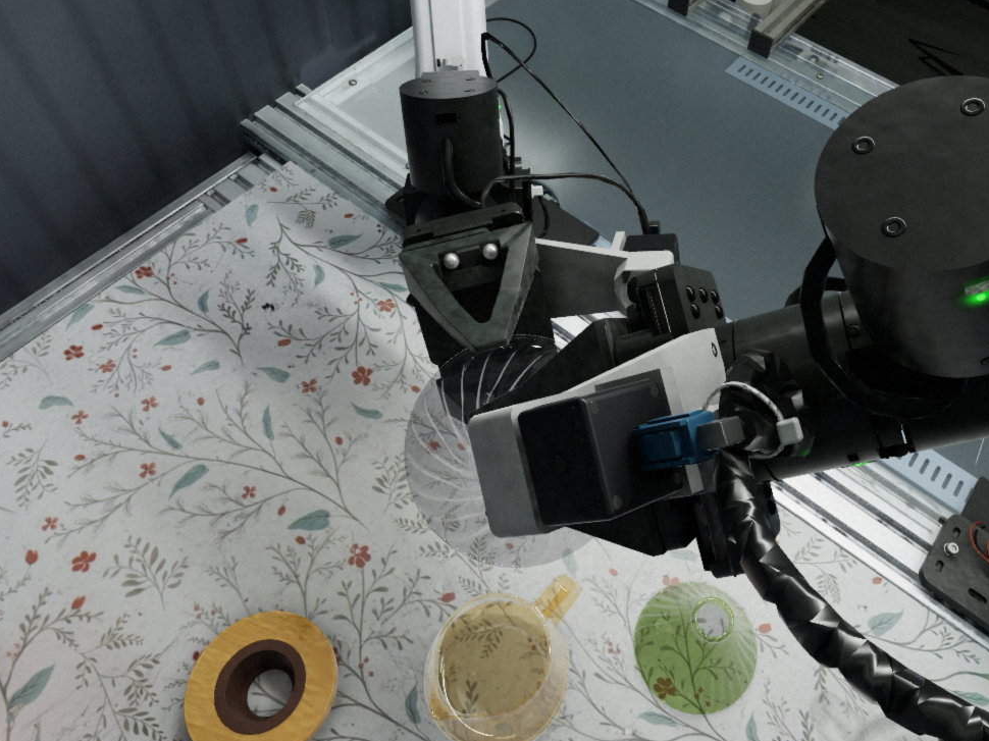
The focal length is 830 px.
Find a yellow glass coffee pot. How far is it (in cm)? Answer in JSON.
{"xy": [512, 676], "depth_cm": 61.8}
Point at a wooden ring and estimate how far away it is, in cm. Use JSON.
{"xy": [219, 735], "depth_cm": 56.1}
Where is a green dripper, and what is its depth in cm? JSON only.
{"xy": [716, 676], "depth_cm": 59.9}
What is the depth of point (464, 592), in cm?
65.5
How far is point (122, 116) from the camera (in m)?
0.806
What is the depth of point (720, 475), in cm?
20.1
